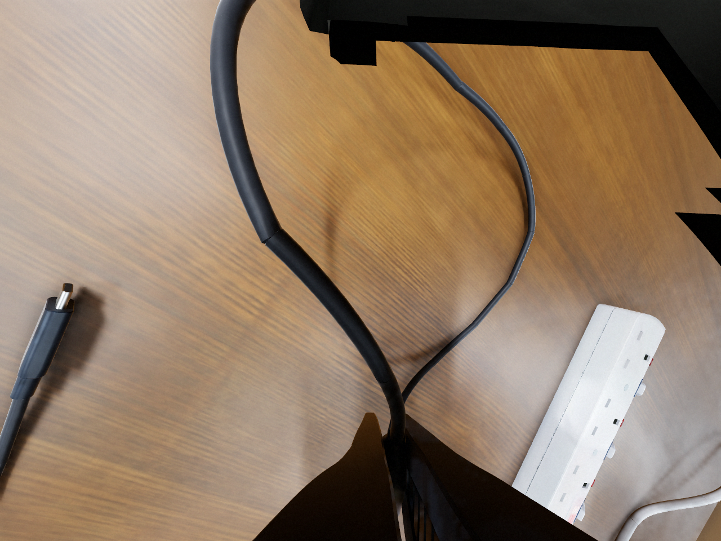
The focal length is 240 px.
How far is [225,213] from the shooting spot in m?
0.102

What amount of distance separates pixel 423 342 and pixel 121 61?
17.7 cm

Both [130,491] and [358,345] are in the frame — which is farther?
[130,491]

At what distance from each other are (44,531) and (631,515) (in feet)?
1.643

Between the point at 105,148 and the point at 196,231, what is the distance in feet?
0.126

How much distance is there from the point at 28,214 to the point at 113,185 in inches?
1.05

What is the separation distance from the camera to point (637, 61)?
16.5cm

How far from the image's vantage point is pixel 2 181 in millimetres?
80

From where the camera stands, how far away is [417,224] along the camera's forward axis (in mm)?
131

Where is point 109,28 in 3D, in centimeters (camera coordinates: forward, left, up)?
(8.2, 8.4, 8.1)

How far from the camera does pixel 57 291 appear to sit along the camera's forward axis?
8.9cm

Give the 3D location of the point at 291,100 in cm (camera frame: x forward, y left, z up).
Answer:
(10.3, 2.9, 7.1)

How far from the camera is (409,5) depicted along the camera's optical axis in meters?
0.013

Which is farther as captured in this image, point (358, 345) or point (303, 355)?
point (303, 355)

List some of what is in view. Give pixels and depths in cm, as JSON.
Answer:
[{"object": "white power strip", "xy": [578, 438], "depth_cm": 17.4}, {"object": "black charger cable", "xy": [248, 174], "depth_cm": 3.6}, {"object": "white power cord", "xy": [707, 497], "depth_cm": 27.6}]

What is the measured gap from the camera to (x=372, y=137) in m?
0.116

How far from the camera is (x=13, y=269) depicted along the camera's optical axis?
0.084 metres

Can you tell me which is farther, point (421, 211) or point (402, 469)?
point (421, 211)
